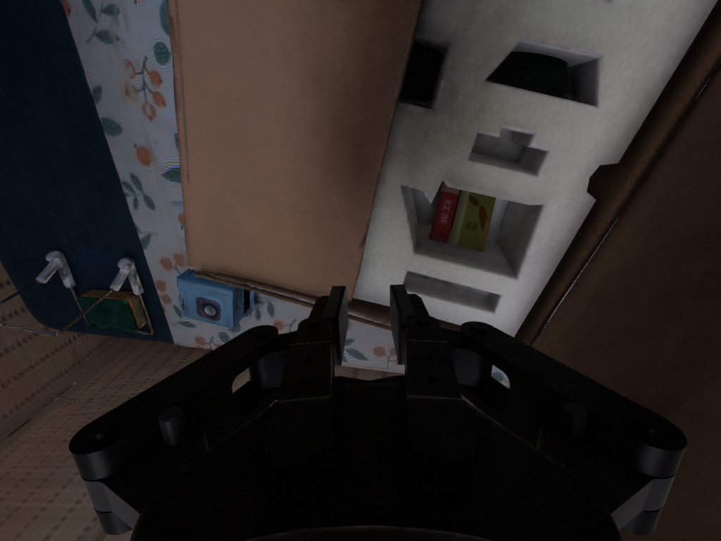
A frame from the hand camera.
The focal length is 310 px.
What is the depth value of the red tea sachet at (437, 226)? 0.30m
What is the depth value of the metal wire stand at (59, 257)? 0.55m
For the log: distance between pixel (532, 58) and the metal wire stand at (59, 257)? 0.74m
